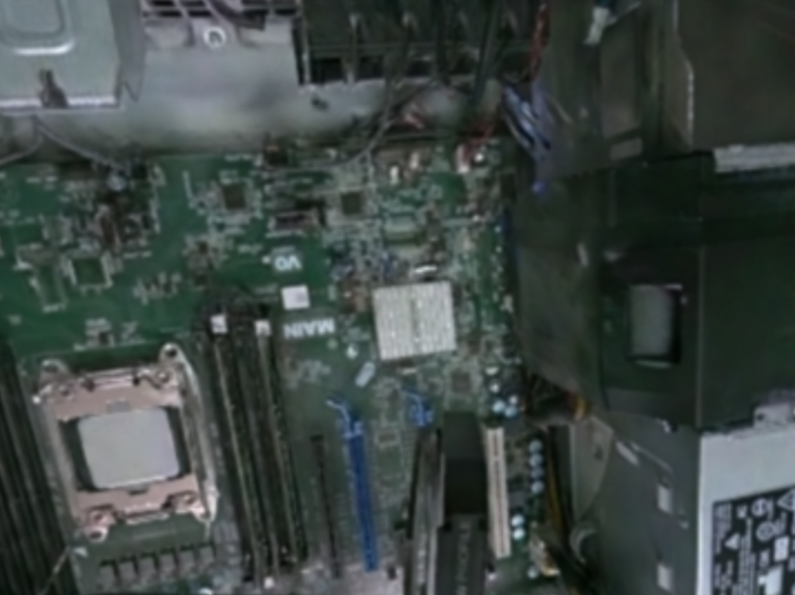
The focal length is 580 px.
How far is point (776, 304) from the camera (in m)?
0.211
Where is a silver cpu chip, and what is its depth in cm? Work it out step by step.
Position in the image: (136, 460)
Opposite edges: (120, 401), (142, 490)
Size in pixels = sqrt((142 - 120)^2 + (490 - 401)^2) = 92 px
True size ≈ 4.9 cm
Depth = focal length * true size / size in pixels = 580 * 4.9 / 92 = 30.9 cm
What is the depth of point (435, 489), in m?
0.123
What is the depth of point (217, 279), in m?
0.302
